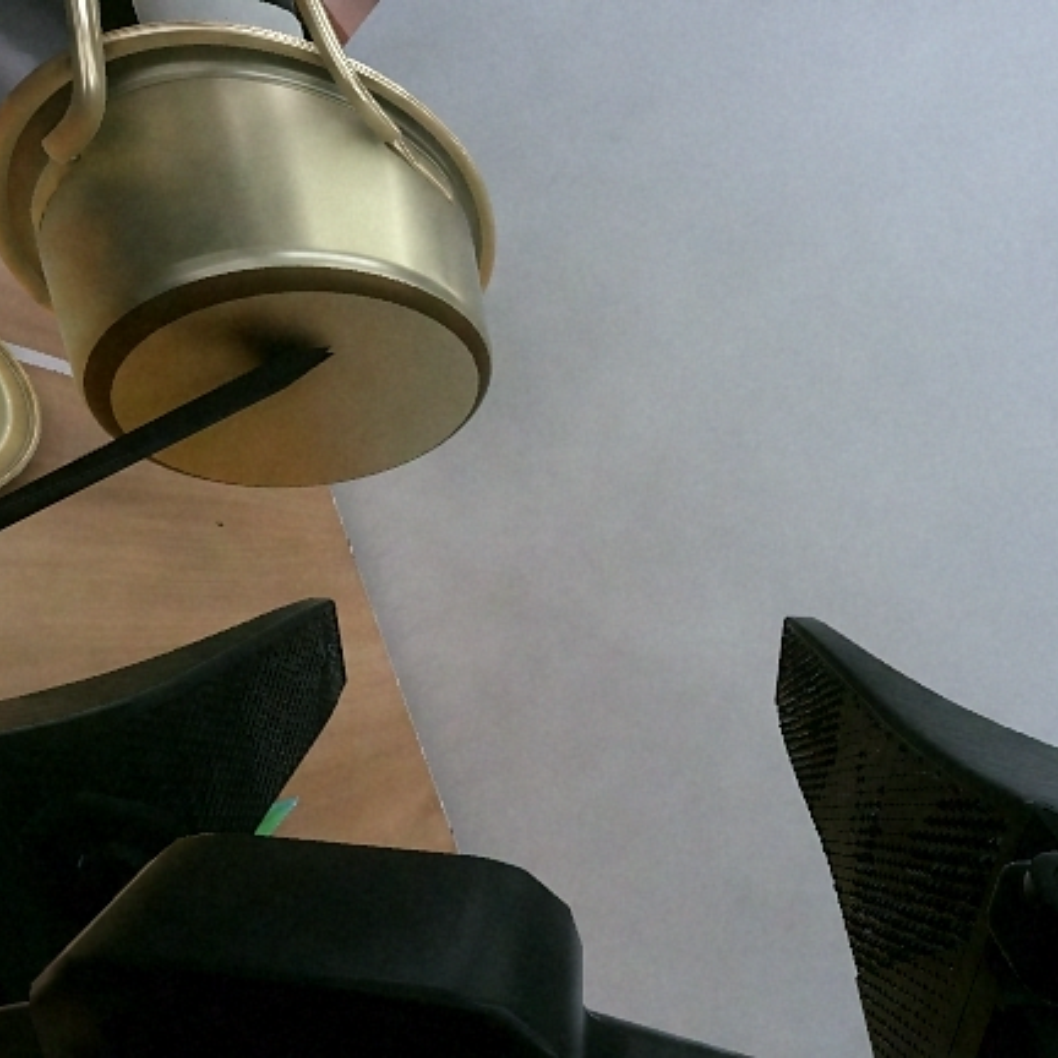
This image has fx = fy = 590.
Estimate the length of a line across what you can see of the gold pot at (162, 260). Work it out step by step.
Real size: about 14.5 cm
Edge pixels: (237, 24), (237, 484)
Size in the image = 484 - 24 = 460 px
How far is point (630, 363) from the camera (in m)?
0.410
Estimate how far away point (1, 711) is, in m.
0.066
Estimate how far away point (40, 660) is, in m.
0.279
